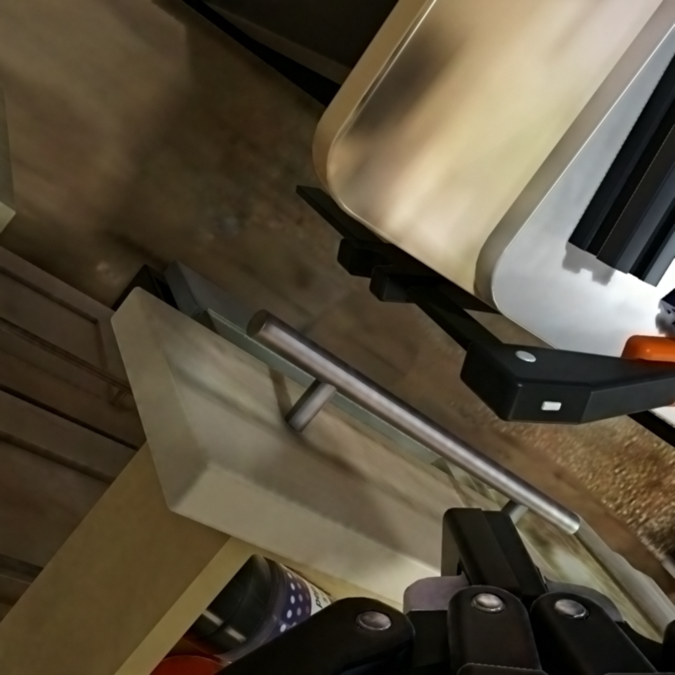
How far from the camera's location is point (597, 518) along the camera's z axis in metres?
1.680

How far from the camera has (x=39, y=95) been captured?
89.1 centimetres

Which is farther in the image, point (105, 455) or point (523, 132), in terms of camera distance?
point (105, 455)

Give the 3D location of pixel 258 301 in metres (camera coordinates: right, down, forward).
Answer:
(-0.118, -0.054, 1.121)

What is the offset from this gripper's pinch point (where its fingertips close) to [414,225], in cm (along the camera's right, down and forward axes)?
(-0.2, -8.5, 9.9)

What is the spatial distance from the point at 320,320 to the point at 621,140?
0.924 meters

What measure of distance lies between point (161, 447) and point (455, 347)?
3.666 ft

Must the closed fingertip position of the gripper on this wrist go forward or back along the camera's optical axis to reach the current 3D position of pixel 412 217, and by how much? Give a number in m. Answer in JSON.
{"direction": "forward", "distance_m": 0.097}

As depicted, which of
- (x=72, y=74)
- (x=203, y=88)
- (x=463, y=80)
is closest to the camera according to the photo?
(x=463, y=80)

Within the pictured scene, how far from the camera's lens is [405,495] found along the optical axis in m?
0.303

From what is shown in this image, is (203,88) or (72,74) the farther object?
(203,88)

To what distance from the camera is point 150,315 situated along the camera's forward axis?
263mm

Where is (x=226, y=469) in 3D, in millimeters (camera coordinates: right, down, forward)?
(-29, 35, 199)

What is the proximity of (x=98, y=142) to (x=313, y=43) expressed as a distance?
51.3 centimetres

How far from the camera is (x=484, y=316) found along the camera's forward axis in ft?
4.240

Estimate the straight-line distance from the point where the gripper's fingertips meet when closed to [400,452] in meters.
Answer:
0.200

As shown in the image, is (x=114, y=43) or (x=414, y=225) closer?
(x=414, y=225)

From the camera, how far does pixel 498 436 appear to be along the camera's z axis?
1.442 m

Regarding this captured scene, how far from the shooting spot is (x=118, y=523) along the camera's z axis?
0.932 ft

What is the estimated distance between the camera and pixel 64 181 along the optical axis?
37.20 inches

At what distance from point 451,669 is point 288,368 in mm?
781

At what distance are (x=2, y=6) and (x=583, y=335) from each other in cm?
80.3

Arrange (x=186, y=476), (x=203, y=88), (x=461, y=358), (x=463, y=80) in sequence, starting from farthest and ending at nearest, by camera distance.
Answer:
(x=461, y=358) → (x=203, y=88) → (x=463, y=80) → (x=186, y=476)

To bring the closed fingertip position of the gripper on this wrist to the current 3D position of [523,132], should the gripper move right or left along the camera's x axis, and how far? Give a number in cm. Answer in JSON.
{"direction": "right", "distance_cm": 3.5}

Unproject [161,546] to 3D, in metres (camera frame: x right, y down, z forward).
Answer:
(-0.060, 0.071, 0.255)

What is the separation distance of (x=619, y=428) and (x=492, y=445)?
0.313m

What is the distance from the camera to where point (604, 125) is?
0.255 m
